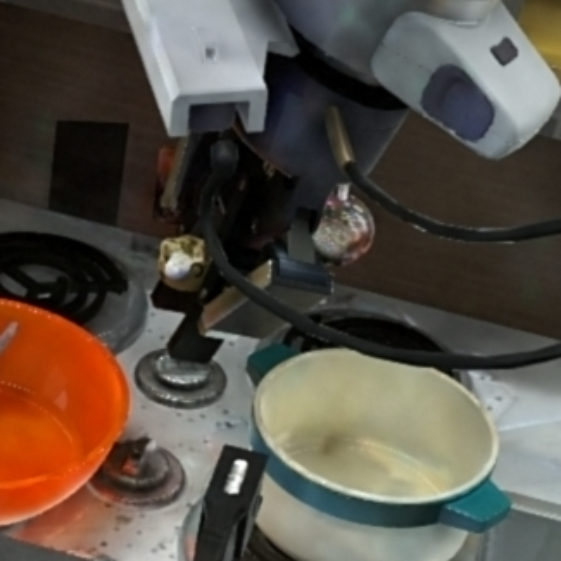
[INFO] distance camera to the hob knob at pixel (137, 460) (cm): 88
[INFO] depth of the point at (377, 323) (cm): 103
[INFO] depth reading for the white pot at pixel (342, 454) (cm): 91
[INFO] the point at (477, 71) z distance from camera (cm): 68
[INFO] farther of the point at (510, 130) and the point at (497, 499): point at (497, 499)
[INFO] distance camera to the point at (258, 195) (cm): 75
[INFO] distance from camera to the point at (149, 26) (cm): 67
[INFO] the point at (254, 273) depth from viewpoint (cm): 73
